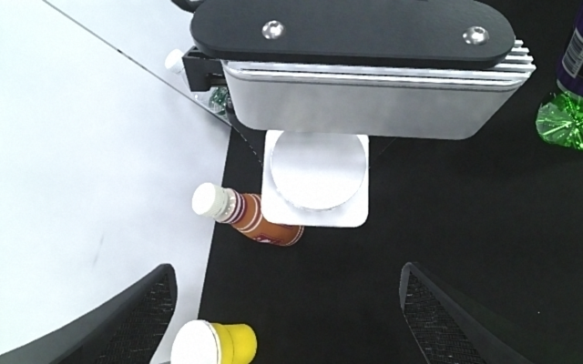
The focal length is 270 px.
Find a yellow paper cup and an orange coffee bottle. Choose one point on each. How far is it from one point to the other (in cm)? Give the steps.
Yellow paper cup: pixel (233, 348), depth ≈ 32.3 cm
Orange coffee bottle: pixel (217, 207), depth ≈ 26.1 cm
Difference across the image ≈ 17.7 cm
Depth difference = 32.3 - 26.1 = 6.2 cm
Total distance = √(difference across the image² + depth difference²) = √(17.7² + 6.2²) = 18.8 cm
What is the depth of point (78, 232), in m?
0.31
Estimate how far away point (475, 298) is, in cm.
26.1
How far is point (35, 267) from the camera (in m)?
0.28
